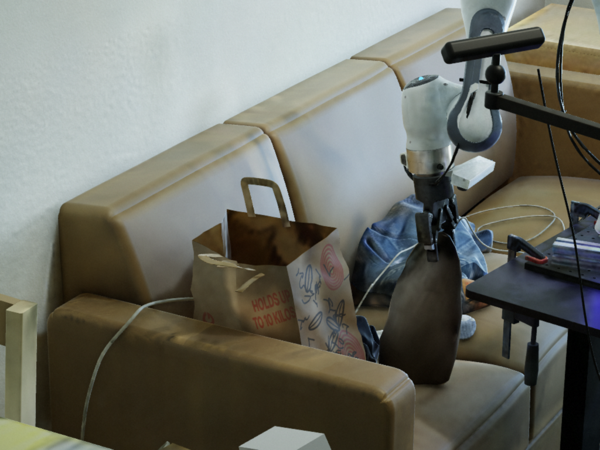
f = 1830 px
Query: What's the straight distance from point [33, 392] over to point [19, 18]?
1) 8.2 ft
2) 5.8 ft
3) 2.9 ft
4) 4.1 ft
Result: 3
Query: I want to know how far point [96, 69] is from the camera.
1) 5.3 ft
2) 11.3 ft
Result: 2
Query: What's the camera's distance to point [282, 77]?
1) 3.3 ft
2) 27.3 ft
3) 13.5 ft
4) 6.7 ft
Result: 3
Query: what is distance between point [282, 77] and point [197, 392]
1) 3.5 ft
2) 6.5 ft
Result: 1
Query: Does the camera see point [33, 392] at a greater distance than point [19, 18]?
1) Yes
2) No
Result: 2
